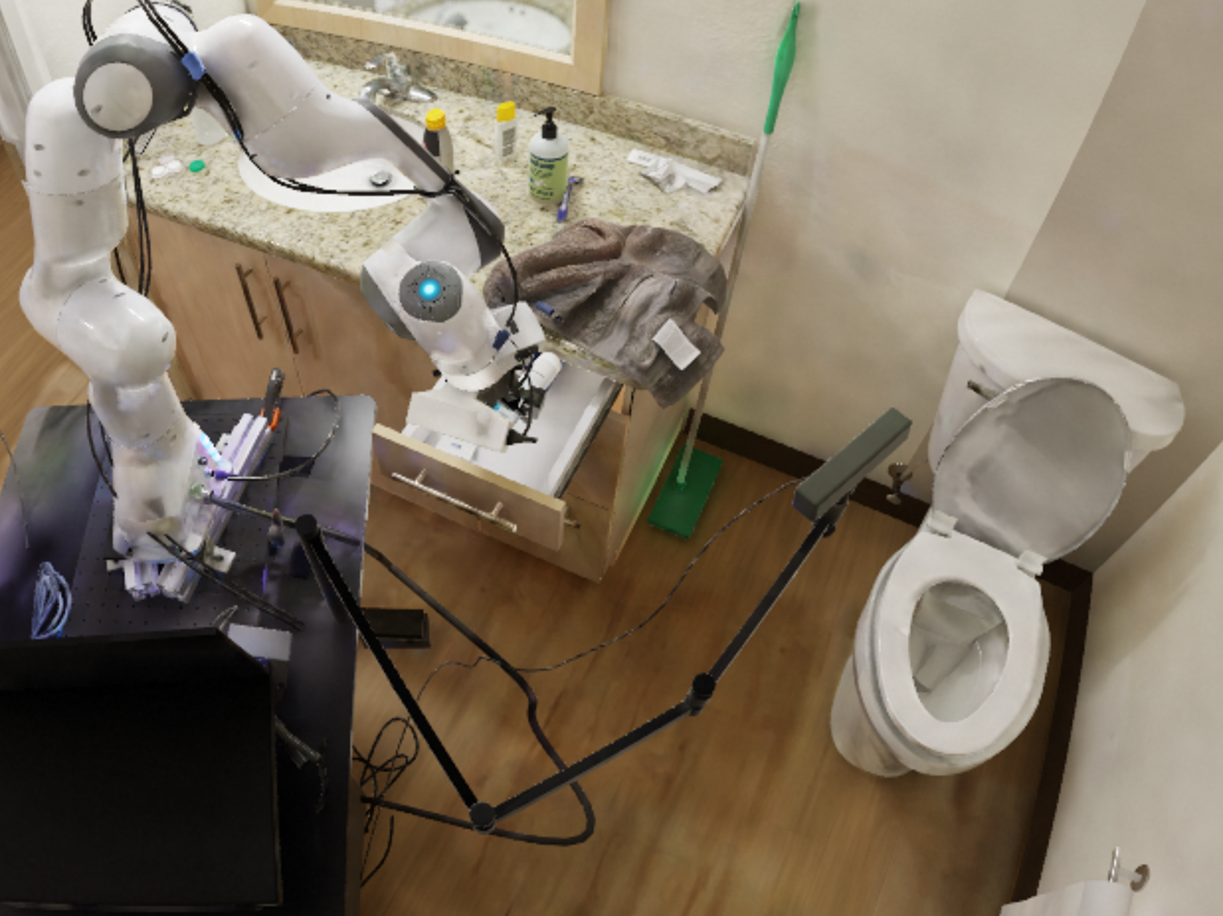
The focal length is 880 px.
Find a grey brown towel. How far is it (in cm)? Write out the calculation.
Pixel: (602, 270)
Edges: (553, 237), (722, 353)
Span in the image = √((722 - 553)² + (353 - 237)²) = 205 px
True span ≈ 31.2 cm
Depth = focal length × true span / span in the image = 880 × 31.2 / 205 = 133.9 cm
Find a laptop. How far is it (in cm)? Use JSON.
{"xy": [145, 782], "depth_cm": 88.3}
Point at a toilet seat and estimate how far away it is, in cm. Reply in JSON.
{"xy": [1026, 643], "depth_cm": 147.4}
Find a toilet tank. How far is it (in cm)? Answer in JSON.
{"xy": [1000, 351], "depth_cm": 138.4}
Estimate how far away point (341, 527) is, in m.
1.253
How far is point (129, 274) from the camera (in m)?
1.776
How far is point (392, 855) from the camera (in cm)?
163.8
